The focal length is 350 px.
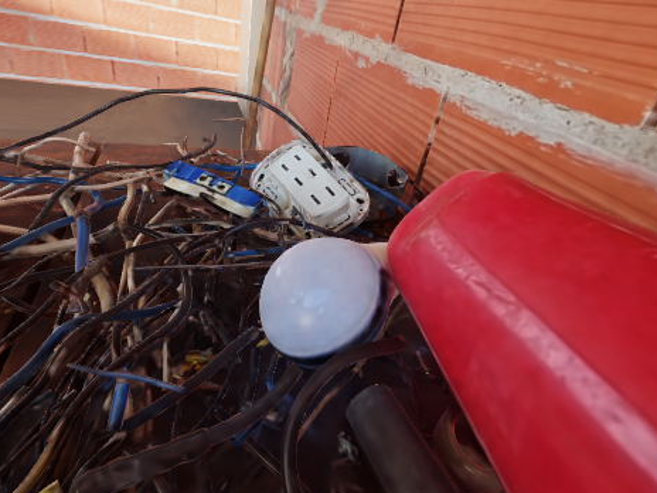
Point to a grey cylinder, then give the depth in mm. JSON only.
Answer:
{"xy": [374, 418], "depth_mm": 157}

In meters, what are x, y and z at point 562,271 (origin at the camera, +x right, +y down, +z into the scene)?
(0.071, 0.007, 0.099)

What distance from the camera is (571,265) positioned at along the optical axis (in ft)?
0.323

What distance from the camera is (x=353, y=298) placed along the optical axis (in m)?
0.156

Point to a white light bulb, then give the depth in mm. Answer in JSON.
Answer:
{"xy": [334, 302], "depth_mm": 155}

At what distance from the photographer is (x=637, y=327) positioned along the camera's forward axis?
0.254ft

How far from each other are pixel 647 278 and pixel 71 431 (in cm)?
19.4

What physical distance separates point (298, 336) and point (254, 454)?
0.163 feet

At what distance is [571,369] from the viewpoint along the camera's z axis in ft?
0.265

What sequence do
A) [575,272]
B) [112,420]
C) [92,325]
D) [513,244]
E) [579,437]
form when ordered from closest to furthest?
[579,437] < [575,272] < [513,244] < [112,420] < [92,325]

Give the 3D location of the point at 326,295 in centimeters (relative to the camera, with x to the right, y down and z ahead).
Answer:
(0.1, 2.0, 15.6)

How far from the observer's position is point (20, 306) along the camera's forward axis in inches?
7.71

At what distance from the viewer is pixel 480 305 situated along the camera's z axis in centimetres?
11.0

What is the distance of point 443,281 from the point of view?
13.0 centimetres

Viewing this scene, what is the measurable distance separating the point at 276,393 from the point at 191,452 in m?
0.035

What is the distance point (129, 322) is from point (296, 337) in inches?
3.74

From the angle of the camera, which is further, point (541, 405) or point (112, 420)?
point (112, 420)

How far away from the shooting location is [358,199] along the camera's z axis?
11.00 inches

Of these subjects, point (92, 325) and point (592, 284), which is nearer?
point (592, 284)
